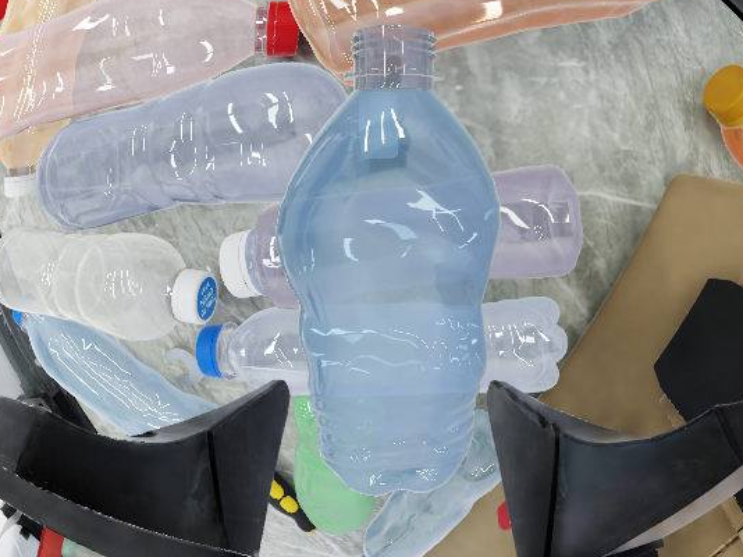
A gripper closing on the blue plastic bottle near (362, 256) needs an opening of about 3.0 inches.
